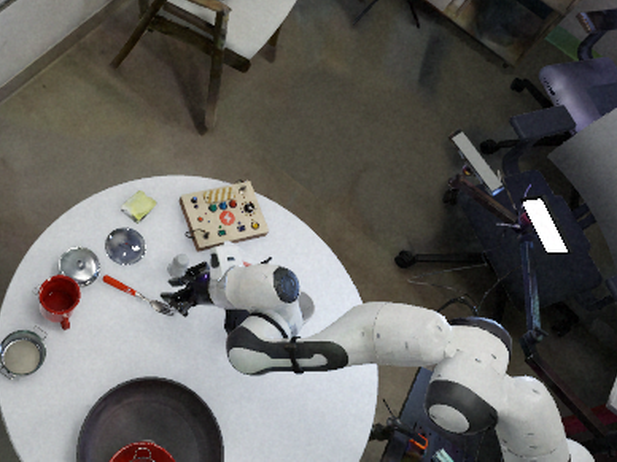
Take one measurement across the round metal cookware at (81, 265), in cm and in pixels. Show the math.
Real size ~ 9.5 cm
Edges: (63, 254), (97, 276)
Size in the image = sqrt((97 - 63)**2 + (276 - 254)**2) = 40 px
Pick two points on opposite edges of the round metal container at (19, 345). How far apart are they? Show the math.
Real size ~ 10.5 cm
Edges: (22, 330), (22, 377)
Size in the image = 377 - 330 = 47 px
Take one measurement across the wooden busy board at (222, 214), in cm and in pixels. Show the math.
Real size ~ 19.6 cm
Edges: (187, 224), (258, 206)
Size in the image = sqrt((258 - 187)**2 + (224 - 206)**2) = 73 px
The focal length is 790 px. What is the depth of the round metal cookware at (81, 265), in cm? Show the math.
Distance = focal length * real size / size in the image = 790 * 9.5 / 40 = 187.6 cm
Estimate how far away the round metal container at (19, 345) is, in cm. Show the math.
Distance = focal length * real size / size in the image = 790 * 10.5 / 47 = 176.5 cm
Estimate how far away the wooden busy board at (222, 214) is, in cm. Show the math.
Distance = focal length * real size / size in the image = 790 * 19.6 / 73 = 212.1 cm
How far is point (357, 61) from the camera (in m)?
3.40
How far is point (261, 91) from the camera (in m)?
3.18
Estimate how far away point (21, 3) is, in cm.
249.0
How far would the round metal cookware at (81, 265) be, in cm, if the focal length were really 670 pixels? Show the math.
Distance = focal length * real size / size in the image = 670 * 9.5 / 40 = 159.1 cm
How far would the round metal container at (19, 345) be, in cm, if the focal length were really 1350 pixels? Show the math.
Distance = focal length * real size / size in the image = 1350 * 10.5 / 47 = 301.6 cm
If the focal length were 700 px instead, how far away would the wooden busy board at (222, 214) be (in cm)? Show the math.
Distance = focal length * real size / size in the image = 700 * 19.6 / 73 = 187.9 cm
